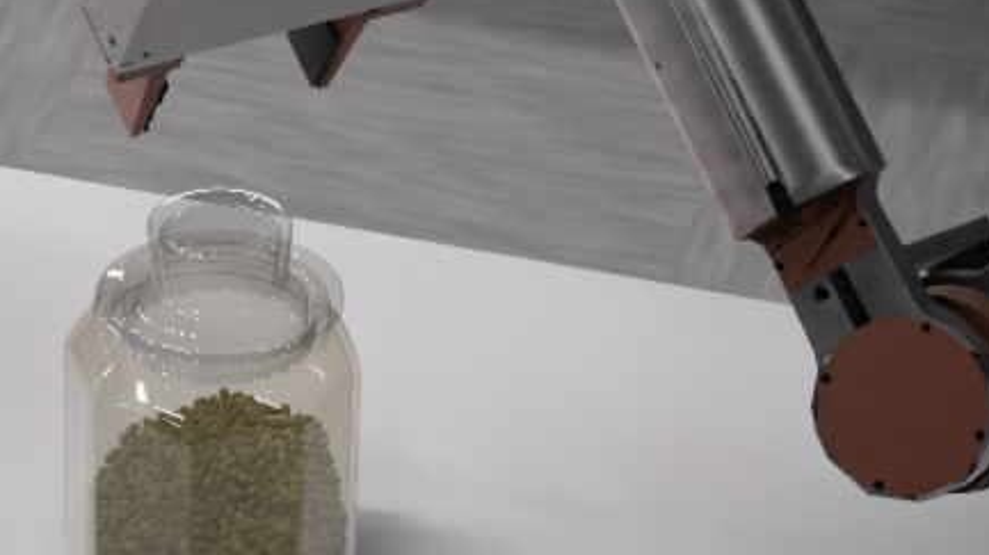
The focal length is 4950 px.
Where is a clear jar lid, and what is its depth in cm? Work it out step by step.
Location: (243, 256)
Edge pixels: (145, 367), (292, 220)
Size in the image = sqrt((292 - 145)^2 + (367 - 220)^2) = 208 px
Physical size ≈ 8.3 cm
Distance from the camera = focal length * physical size / size in the image = 4950 * 8.3 / 208 = 197.5 cm
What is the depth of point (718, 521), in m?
2.137
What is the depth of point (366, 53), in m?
3.896
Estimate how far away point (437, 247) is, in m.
2.307
